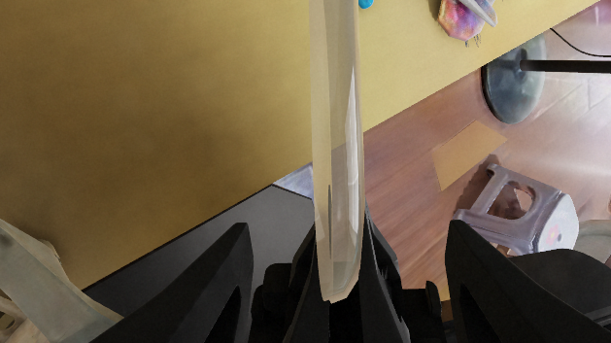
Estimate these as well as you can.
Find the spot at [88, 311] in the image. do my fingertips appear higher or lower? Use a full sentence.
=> In the image, the fingertips appear higher than the spot at [88, 311].
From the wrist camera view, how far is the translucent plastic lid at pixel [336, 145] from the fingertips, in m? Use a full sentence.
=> Right now, the translucent plastic lid at pixel [336, 145] is 0.024 m from the gripper tips.
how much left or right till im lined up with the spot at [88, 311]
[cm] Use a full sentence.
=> The lateral offset of the spot at [88, 311] from the gripper fingertips is 9.4 cm left.
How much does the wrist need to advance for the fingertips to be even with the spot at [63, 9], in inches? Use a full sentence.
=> Projected onto the approach axis, the distance from the fingertips to the spot at [63, 9] comes to 7.7 in.
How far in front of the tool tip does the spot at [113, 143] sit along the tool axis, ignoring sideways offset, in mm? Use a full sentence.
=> Measured along the approach axis, the fingertips are short of the spot at [113, 143] by 176 mm.
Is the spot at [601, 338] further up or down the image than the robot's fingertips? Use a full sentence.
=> In the image, the spot at [601, 338] appears further down.
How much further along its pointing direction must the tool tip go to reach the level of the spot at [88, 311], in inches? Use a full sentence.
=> Moving straight along its axis, the tool tip reaches the level of the spot at [88, 311] after 0.9 in.
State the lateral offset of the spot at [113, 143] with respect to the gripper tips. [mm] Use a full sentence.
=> The arm's lateral step to align the jaws with the spot at [113, 143] is 157 mm left.
